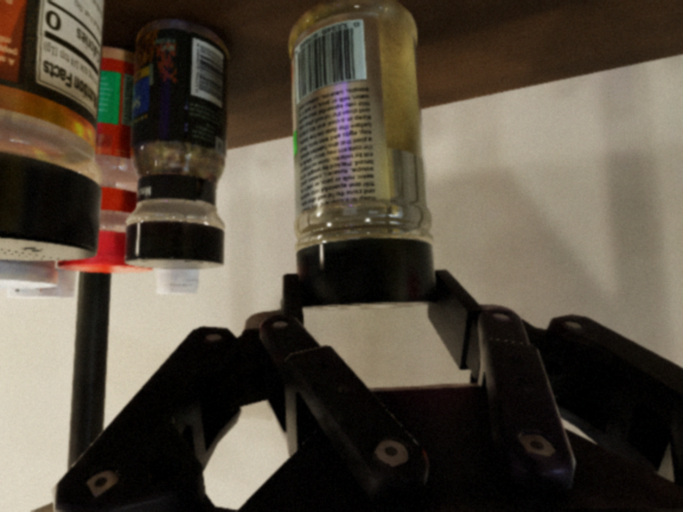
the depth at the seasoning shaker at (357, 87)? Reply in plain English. Estimated at 6 in.
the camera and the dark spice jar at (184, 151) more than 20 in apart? No.
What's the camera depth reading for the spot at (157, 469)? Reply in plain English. Roughly 3 in.
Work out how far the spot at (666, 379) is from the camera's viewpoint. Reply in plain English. It's 4 in away.
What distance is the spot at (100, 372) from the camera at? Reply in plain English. Roughly 15 in.
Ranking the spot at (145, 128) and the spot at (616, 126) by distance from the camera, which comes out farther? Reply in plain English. The spot at (616, 126) is further.
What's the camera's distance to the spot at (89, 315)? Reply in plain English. I'd say 15 in.
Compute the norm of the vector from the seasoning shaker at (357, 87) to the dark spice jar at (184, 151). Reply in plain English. About 4 in, straight-line.
